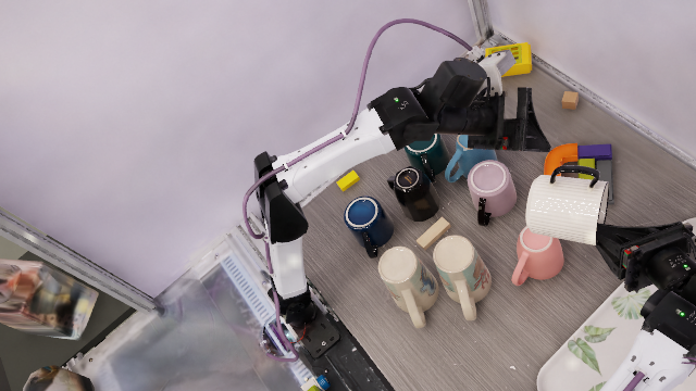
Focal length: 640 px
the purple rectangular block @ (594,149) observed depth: 128 cm.
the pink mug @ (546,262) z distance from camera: 115 cm.
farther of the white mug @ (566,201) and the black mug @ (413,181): The black mug.
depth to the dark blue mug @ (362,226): 130 cm.
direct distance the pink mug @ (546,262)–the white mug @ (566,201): 31 cm.
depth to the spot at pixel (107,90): 111 cm.
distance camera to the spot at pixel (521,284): 120 cm.
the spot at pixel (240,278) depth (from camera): 144 cm.
